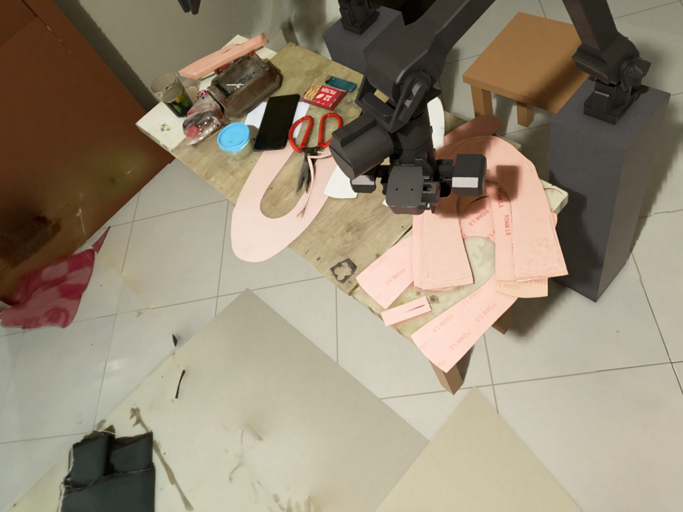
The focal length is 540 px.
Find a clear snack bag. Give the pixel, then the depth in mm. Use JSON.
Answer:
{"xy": [195, 129], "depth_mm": 1212}

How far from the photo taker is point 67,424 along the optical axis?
1701mm

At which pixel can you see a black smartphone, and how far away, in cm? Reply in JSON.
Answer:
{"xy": [272, 131], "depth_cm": 117.3}

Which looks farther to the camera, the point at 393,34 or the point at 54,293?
the point at 54,293

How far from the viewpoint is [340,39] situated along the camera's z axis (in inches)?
50.43

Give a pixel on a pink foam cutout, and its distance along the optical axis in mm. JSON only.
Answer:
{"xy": [474, 127], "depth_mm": 1010}

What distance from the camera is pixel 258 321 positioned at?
1675 mm

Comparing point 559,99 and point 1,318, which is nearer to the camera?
point 559,99

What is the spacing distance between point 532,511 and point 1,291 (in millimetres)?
1902

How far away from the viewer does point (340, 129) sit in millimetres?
637

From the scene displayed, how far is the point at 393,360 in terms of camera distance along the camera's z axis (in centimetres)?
147.5

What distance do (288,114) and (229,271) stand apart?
77.4cm

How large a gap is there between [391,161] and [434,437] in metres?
0.87

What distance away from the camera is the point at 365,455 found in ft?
4.49

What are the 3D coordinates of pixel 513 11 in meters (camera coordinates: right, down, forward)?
(0.652, -0.931, 2.033)

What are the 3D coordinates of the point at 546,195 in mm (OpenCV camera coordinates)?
(343, -102, 895)

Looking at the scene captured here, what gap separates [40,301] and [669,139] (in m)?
2.20

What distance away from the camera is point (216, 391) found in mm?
1594

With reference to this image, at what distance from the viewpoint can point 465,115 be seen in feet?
6.04

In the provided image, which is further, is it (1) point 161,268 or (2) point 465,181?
(1) point 161,268
